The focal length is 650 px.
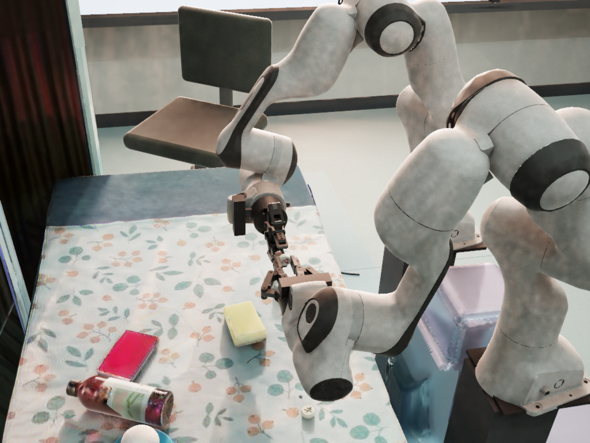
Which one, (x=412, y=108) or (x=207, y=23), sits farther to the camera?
(x=207, y=23)

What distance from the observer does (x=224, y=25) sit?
2759 mm

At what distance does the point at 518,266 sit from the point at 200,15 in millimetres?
2066

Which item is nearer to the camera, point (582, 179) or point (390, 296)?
point (582, 179)

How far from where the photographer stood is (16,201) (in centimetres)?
186.9

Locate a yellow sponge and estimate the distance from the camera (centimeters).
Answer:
(248, 327), 135.8 centimeters

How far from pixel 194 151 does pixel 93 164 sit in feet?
2.18

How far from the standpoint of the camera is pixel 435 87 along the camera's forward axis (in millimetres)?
1389

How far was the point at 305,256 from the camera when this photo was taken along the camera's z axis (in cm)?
160.9

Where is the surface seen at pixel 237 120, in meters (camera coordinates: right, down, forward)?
(-0.124, -0.216, 1.402)

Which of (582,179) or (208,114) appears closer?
(582,179)

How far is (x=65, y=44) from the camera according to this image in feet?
5.71

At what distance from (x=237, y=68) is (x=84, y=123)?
3.593 feet

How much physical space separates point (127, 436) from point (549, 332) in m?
0.75

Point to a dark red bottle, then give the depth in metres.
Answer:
(92, 389), 1.171 metres

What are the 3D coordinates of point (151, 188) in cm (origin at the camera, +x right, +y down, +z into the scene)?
(-40.7, -9.4, 185.8)

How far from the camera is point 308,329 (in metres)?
1.02

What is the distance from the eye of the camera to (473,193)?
834 mm

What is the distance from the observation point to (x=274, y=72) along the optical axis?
1.33 m
